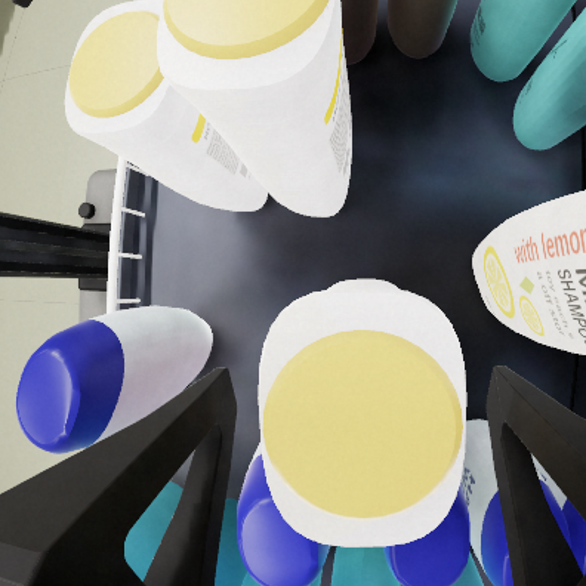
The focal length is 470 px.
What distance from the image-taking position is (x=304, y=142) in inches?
5.47

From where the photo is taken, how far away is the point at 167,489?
1.018 ft

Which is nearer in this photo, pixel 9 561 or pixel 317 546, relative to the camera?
pixel 9 561

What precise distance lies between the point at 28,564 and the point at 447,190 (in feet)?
1.001

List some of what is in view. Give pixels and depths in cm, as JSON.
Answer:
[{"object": "teal bottle", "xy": [585, 70], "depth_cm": 17.0}, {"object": "white bottle", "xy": [258, 95], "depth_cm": 10.1}]

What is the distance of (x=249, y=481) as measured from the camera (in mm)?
171

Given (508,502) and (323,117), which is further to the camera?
(323,117)

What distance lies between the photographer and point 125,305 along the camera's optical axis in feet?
1.068

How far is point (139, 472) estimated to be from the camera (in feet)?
0.229

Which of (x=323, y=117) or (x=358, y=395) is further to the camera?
(x=323, y=117)

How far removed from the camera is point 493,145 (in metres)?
0.293

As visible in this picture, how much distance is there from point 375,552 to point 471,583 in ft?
0.202

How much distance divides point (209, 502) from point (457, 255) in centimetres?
24.8

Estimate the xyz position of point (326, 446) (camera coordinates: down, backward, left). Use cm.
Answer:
(3.1, -9.3, -0.6)

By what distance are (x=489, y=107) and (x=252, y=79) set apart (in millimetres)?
256

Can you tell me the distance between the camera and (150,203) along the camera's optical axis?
331 mm

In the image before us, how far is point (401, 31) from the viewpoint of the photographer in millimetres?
265

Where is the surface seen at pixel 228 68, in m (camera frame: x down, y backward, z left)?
(-0.051, -0.099, 0.016)
